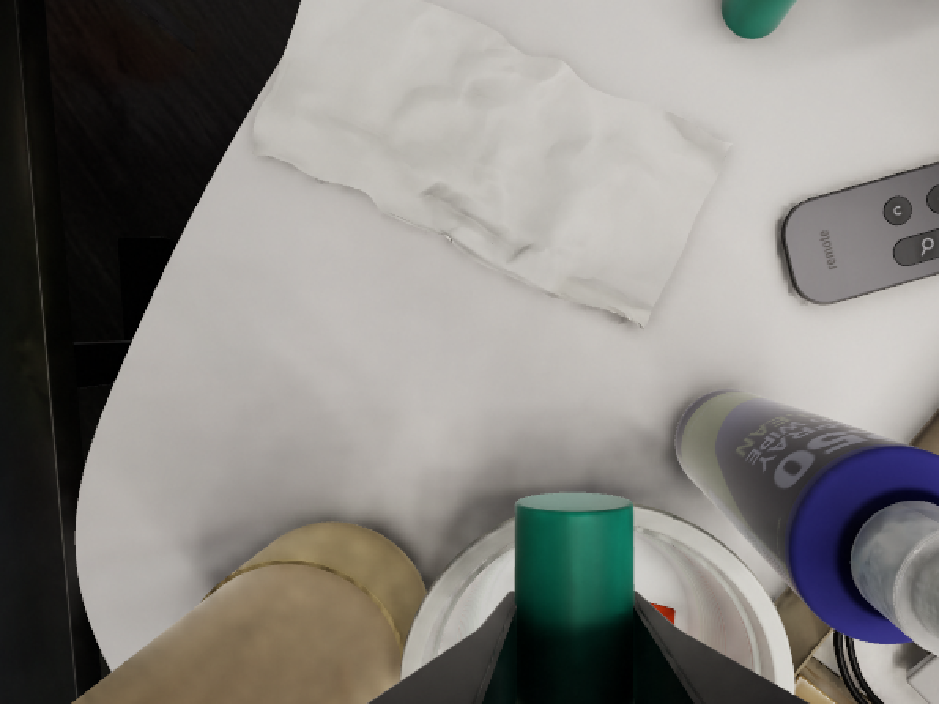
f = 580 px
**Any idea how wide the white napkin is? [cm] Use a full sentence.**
Side to side, the width of the white napkin is about 9.0 cm.

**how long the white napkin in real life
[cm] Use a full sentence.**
The longest visible dimension of the white napkin is 20.1 cm.

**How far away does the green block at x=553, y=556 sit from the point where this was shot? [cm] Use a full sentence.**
Along the camera's viewing axis, the green block at x=553, y=556 is 13.0 cm out.

